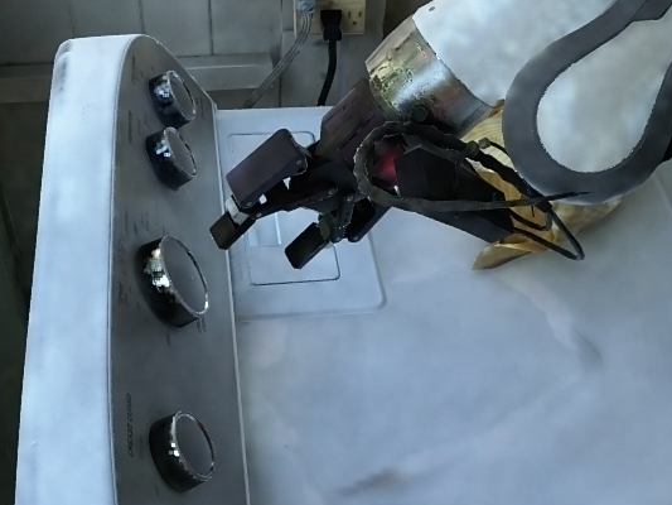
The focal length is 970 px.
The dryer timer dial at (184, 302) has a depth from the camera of 72.9 cm.
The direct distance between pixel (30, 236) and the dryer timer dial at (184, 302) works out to 78.8 cm.
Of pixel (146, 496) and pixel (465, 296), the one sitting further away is pixel (465, 296).
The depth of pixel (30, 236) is 144.2 cm.
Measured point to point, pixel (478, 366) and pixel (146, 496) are 35.9 cm apart.
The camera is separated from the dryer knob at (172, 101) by 90.4 cm.
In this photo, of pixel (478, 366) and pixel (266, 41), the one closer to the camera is pixel (478, 366).
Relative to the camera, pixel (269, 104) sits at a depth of 134.3 cm.
